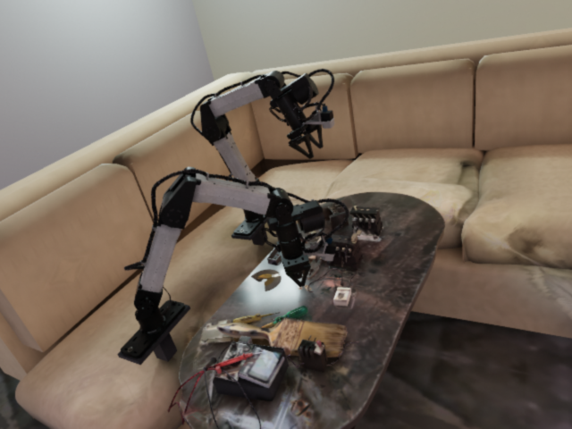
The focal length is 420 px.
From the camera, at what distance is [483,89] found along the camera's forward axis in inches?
69.00

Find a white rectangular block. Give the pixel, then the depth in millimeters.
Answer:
[340,296], 1082 millimeters

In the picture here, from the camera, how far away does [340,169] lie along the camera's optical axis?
2063 mm

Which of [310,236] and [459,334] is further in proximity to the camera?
[459,334]

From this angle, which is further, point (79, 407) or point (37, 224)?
point (37, 224)

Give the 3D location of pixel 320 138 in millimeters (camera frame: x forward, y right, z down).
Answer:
(1337, 109, -245)

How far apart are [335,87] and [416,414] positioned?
1407mm

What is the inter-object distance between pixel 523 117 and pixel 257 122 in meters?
1.247

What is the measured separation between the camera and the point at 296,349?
938mm

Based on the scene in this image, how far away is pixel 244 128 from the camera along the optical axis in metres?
2.203

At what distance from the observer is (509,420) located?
1260mm

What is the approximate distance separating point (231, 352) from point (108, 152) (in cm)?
106.0

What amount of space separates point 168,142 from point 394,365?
1239 millimetres

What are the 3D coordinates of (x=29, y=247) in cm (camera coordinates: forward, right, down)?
(123.3, -78.4, 9.9)

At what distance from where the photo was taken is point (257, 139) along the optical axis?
91.56 inches

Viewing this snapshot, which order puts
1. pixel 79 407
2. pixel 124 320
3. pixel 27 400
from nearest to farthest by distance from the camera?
pixel 79 407, pixel 27 400, pixel 124 320

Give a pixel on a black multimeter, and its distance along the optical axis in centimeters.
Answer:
(257, 378), 85.0 centimeters

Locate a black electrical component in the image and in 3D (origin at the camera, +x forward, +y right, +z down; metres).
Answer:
(307, 349), at (0.870, 0.045, 0.280)

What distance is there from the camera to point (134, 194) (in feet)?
5.180

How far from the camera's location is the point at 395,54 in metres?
1.980
